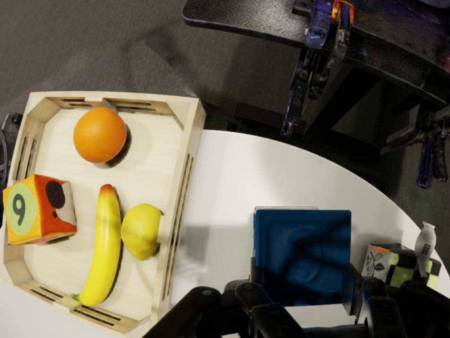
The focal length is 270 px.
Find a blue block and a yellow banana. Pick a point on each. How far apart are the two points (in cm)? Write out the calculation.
Blue block: pixel (321, 242), depth ~ 14.7 cm
Yellow banana: pixel (102, 248), depth ~ 30.1 cm
Gap in the image plane ~ 21.9 cm
Depth gap = 30.1 - 14.7 = 15.4 cm
Distance = sqrt(gap in the image plane**2 + depth gap**2) = sqrt(21.9**2 + 15.4**2) = 26.8 cm
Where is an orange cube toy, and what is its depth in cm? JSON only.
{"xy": [27, 200], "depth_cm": 26.1}
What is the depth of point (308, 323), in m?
0.33
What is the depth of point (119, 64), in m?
1.12
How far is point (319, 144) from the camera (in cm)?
107.1
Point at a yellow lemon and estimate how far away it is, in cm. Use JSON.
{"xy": [138, 220], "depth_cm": 28.1}
